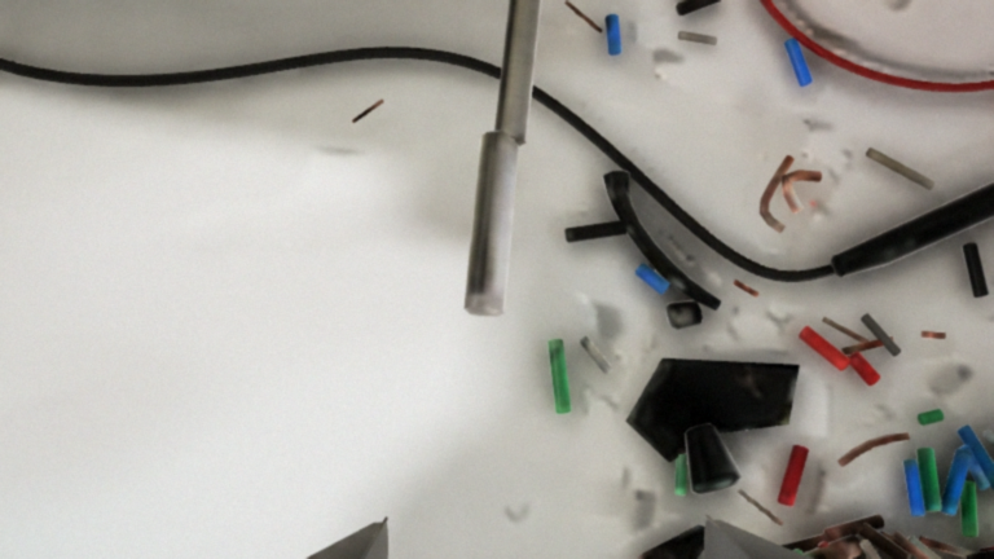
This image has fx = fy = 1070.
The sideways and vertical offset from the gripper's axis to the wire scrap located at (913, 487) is 10 cm to the right and 4 cm down.
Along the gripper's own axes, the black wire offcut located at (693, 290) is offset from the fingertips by 5 cm to the right, 1 cm up and 14 cm forward.
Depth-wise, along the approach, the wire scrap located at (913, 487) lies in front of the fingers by 12 cm.
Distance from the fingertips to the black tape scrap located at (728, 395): 14 cm.
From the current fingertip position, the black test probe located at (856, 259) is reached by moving 9 cm to the right, 2 cm up and 14 cm forward.
